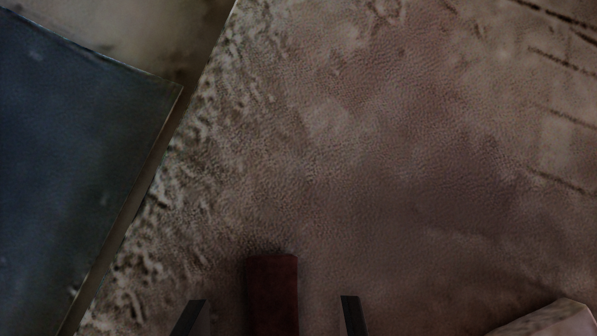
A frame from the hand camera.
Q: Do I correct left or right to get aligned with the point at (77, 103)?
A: Left
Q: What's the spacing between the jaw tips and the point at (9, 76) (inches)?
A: Approx. 6.5 inches
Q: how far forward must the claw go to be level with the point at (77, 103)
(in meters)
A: Approx. 0.050 meters
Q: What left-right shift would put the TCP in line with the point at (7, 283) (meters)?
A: Left by 0.121 meters
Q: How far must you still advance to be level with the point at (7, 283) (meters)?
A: Approx. 0.031 meters
